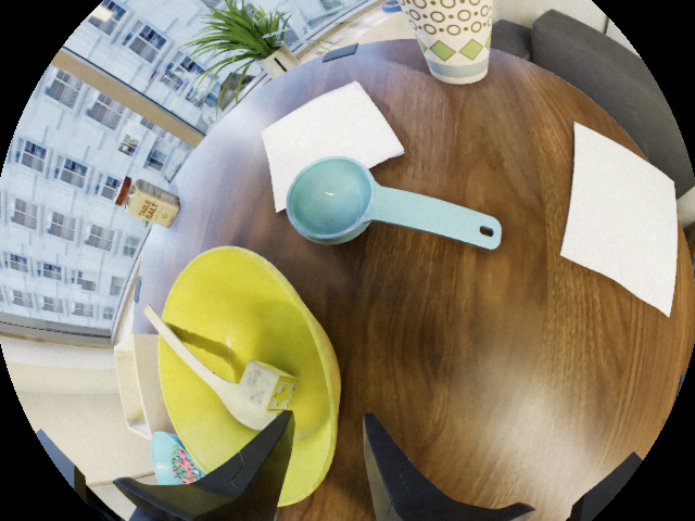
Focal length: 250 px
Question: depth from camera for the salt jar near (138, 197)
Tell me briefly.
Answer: Around 0.245 m.

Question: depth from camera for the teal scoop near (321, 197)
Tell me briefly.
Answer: Around 0.185 m.

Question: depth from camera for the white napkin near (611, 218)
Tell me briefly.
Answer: Around 0.097 m.

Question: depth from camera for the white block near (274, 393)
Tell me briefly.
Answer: Around 0.140 m.

